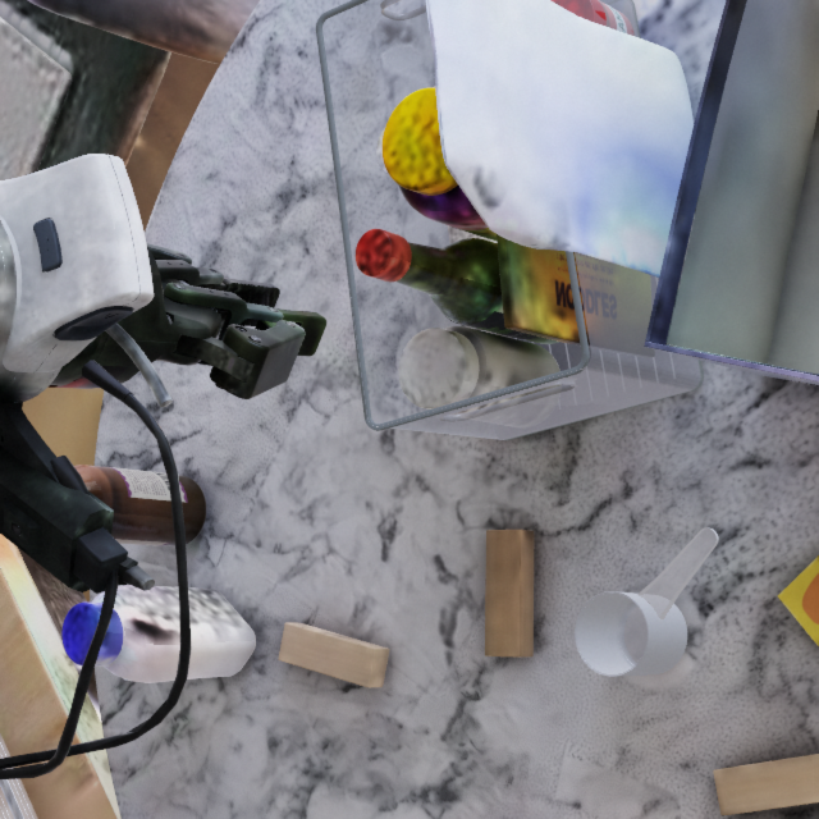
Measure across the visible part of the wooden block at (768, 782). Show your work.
Actual size: about 2.5 cm
Edges: (765, 761), (772, 808)
Apparent size = sqrt((772 - 765)^2 + (808 - 761)^2) = 48 px
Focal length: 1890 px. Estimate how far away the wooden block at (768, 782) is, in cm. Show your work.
Depth = focal length * actual size / apparent size = 1890 * 2.5 / 48 = 98.4 cm
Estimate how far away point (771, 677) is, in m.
1.029
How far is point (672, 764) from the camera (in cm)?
105.9
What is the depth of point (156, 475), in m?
1.257
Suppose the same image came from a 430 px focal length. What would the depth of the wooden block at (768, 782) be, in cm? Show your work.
Depth = focal length * actual size / apparent size = 430 * 2.5 / 48 = 22.4 cm
